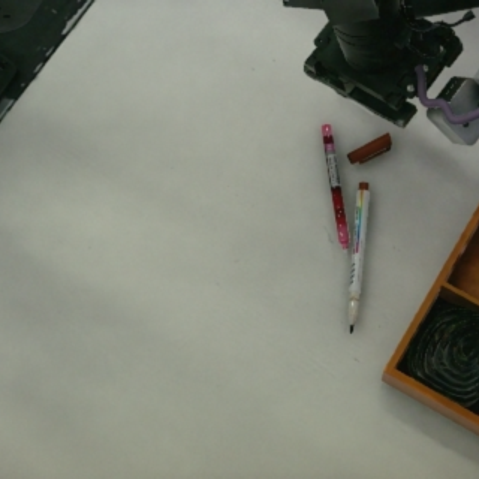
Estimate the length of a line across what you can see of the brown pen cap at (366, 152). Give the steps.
True span ≈ 4.1 cm
Endpoints: (349, 161), (390, 140)
Span in pixels = √((390 − 349)² + (161 − 140)²) = 46 px
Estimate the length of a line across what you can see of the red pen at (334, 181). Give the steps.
True span ≈ 12.2 cm
Endpoints: (325, 124), (346, 255)
Span in pixels = √((346 − 325)² + (255 − 124)²) = 133 px
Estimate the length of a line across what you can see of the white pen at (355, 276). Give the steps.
True span ≈ 13.5 cm
Endpoints: (351, 333), (364, 182)
Span in pixels = √((364 − 351)² + (333 − 182)²) = 152 px
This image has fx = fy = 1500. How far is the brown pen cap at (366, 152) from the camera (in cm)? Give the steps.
Depth = focal length × true span / span in pixels = 1500 × 4.1 / 46 = 133.7 cm
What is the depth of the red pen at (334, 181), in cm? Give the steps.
Depth = focal length × true span / span in pixels = 1500 × 12.2 / 133 = 137.6 cm
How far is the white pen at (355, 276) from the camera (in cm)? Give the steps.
Depth = focal length × true span / span in pixels = 1500 × 13.5 / 152 = 133.2 cm
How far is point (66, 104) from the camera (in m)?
1.38
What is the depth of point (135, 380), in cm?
130.5
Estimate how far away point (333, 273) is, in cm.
131.8
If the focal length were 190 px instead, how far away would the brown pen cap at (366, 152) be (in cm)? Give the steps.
Depth = focal length × true span / span in pixels = 190 × 4.1 / 46 = 16.9 cm
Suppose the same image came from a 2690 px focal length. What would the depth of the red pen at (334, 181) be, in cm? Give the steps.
Depth = focal length × true span / span in pixels = 2690 × 12.2 / 133 = 246.8 cm
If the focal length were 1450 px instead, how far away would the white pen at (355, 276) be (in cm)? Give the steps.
Depth = focal length × true span / span in pixels = 1450 × 13.5 / 152 = 128.8 cm
